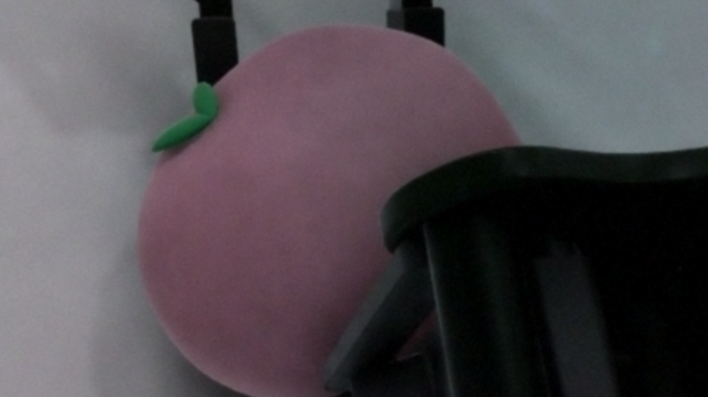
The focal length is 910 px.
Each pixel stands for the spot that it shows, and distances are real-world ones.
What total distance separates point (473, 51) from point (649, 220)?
0.139 metres

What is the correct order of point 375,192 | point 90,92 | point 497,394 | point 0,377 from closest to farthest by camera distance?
point 497,394 → point 375,192 → point 0,377 → point 90,92

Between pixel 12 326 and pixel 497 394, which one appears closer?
pixel 497 394

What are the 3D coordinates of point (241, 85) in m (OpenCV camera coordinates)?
(-0.017, -0.017, 0.138)

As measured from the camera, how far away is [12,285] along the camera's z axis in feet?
0.565

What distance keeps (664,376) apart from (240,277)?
5.9 cm

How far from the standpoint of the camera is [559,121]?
0.204 meters

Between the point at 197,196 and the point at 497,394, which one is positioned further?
the point at 197,196

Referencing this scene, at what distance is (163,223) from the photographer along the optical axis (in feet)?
0.432

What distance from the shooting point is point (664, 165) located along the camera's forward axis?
0.072 meters

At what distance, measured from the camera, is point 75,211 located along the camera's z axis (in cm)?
18.2

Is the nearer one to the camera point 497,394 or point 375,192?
point 497,394

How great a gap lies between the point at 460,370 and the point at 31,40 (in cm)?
16.6

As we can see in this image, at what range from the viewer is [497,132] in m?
0.132

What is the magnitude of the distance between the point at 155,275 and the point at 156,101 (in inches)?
2.88

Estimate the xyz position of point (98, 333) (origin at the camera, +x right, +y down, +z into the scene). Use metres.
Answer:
(-0.046, 0.025, 0.168)

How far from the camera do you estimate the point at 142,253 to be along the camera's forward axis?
13.8 centimetres

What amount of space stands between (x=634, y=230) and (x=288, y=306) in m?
0.053

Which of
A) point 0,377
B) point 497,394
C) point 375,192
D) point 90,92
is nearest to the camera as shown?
point 497,394

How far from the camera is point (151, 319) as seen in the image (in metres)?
0.171

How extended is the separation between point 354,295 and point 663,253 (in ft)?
0.144

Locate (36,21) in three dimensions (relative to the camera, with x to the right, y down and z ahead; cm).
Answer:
(-7.1, -4.0, 20.7)

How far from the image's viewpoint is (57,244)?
0.178 meters
